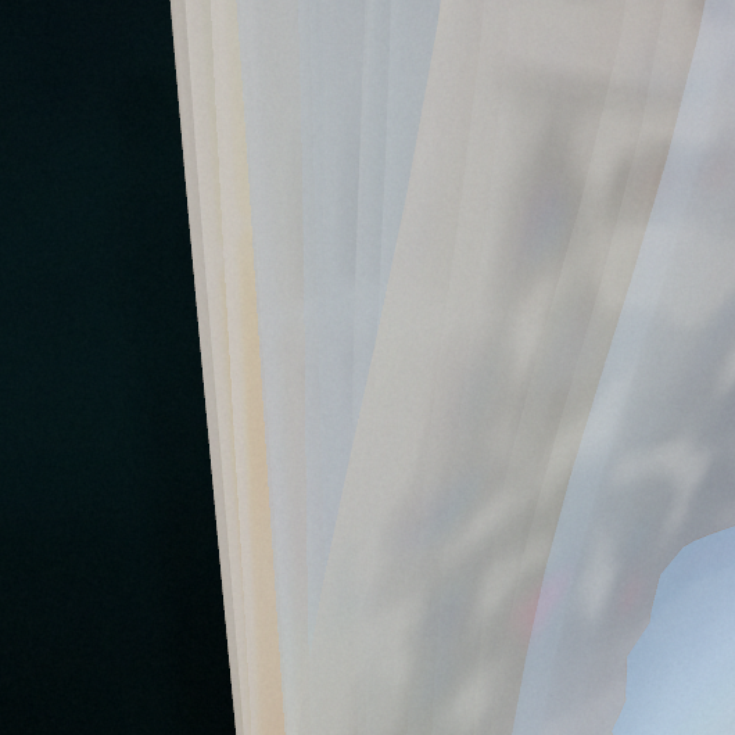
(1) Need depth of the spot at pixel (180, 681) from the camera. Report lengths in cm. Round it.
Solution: 11 cm
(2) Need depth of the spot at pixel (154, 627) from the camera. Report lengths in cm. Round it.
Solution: 11 cm
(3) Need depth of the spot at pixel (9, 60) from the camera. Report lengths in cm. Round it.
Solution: 9 cm
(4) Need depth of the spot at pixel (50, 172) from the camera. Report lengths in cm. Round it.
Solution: 10 cm
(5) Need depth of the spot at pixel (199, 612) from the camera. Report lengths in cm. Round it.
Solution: 11 cm
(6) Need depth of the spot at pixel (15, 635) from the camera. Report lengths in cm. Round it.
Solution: 10 cm
